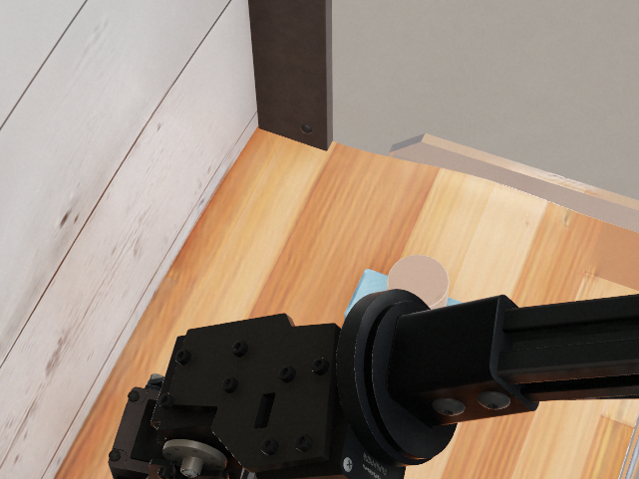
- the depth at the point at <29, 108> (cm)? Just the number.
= 50.6
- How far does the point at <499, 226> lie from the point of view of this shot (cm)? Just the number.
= 73.4
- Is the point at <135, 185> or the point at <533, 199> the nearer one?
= point at <135, 185>
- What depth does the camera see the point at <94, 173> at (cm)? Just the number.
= 58.6
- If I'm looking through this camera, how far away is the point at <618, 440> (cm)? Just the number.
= 67.1
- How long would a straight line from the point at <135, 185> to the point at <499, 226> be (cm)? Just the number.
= 20.6
